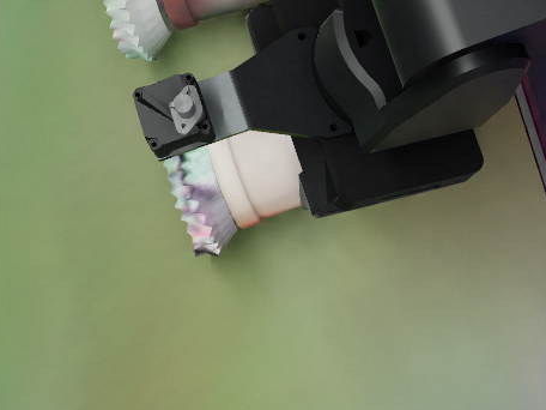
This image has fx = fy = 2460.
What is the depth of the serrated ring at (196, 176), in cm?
111.3
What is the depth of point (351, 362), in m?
1.091
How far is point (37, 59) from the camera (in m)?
1.148
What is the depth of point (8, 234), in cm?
113.7
